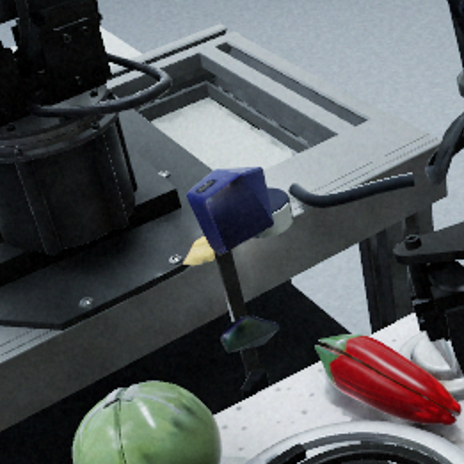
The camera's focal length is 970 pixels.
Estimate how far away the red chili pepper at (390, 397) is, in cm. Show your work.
Physical size ≈ 7.0 cm
Endpoints: (321, 363), (445, 424)
Size in pixels = √((445 − 321)² + (424 − 363)²) = 138 px
Distance = focal length × physical size / size in pixels = 970 × 7.0 / 138 = 49.2 cm
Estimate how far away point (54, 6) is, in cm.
51.1
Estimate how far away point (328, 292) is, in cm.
145.7
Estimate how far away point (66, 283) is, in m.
0.55
